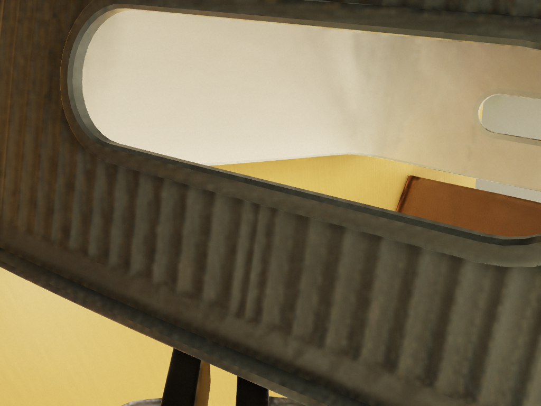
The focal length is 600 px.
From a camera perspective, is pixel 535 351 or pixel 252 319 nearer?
pixel 535 351

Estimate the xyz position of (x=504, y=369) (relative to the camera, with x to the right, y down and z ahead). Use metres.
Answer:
(0.036, 0.025, 0.092)

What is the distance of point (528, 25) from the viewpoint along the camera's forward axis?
0.085 meters

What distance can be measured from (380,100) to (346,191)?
0.081 meters

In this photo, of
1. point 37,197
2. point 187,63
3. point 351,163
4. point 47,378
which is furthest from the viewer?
point 351,163

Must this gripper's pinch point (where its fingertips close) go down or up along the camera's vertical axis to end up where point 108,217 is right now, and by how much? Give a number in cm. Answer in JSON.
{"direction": "up", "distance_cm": 3.6}

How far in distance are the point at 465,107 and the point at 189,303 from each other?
37.9 cm

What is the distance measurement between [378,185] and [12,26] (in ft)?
1.503

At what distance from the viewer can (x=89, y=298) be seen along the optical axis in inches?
5.24

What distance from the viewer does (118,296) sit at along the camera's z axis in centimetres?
13.4

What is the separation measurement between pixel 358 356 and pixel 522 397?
0.026m

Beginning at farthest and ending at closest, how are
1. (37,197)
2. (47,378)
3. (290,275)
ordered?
(47,378) > (37,197) > (290,275)

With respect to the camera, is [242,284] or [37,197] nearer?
[242,284]

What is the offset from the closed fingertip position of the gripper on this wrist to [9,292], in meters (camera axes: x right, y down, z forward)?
(-0.095, -0.003, 0.086)

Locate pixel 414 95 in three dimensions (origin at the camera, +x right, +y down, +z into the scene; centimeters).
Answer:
(11.2, -8.4, 47.3)

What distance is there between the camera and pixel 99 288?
13.6 cm

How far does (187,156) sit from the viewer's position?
317mm

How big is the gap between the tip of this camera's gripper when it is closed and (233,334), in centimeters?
4.6

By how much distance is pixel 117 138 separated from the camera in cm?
27.2

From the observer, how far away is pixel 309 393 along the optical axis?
105 millimetres

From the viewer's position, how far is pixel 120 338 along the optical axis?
1.029 ft

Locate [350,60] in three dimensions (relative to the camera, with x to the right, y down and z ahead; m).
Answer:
(0.059, -0.105, 0.444)

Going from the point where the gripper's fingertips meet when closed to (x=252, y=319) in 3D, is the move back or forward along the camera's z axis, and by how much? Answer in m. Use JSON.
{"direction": "back", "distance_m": 0.046}

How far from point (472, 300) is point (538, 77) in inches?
14.90

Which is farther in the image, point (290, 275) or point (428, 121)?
point (428, 121)

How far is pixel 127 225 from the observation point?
13.1cm
